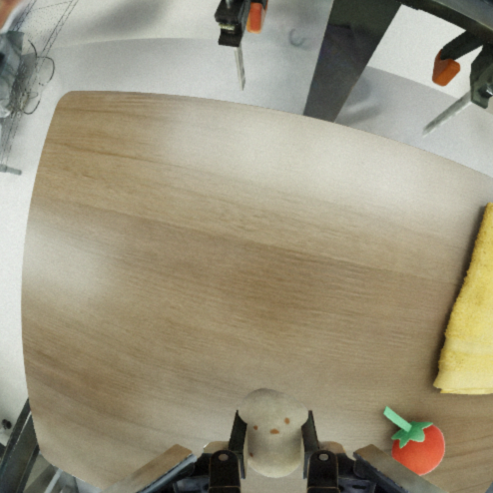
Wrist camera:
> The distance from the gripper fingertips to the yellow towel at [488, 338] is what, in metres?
I'd put it at 0.197 m.
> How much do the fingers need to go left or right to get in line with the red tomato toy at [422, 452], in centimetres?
Just about 12.7 cm to the right.
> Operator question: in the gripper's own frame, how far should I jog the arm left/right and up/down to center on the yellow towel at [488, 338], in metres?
It's 0.189 m to the right and 0.016 m up.
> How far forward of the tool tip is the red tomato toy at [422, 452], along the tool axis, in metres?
Approximately 0.034 m.
